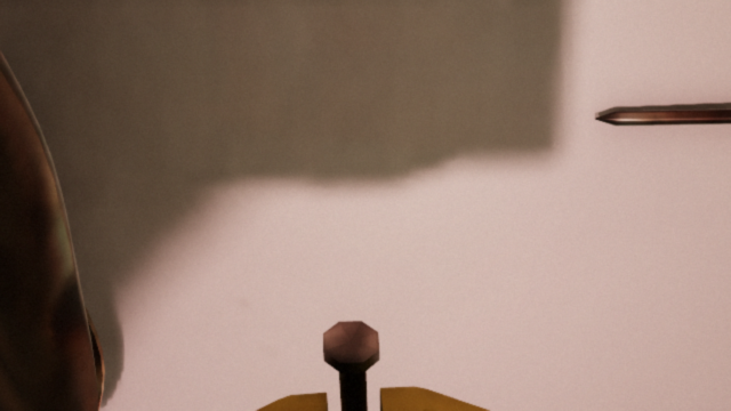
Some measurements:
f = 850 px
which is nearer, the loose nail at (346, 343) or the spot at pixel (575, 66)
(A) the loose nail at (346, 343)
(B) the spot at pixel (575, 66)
(A)
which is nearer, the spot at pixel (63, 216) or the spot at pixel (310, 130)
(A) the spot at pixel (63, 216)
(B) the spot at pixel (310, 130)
(A)
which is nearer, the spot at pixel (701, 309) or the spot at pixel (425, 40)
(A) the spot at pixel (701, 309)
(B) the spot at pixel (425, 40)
(B)
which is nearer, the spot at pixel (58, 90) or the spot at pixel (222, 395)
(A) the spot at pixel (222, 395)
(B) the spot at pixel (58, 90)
(B)
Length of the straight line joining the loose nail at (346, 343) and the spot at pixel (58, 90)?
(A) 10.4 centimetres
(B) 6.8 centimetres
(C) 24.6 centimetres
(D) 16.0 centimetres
(A)
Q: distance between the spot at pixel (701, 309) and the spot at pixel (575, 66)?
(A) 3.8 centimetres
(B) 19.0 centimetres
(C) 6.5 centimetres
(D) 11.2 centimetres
(C)
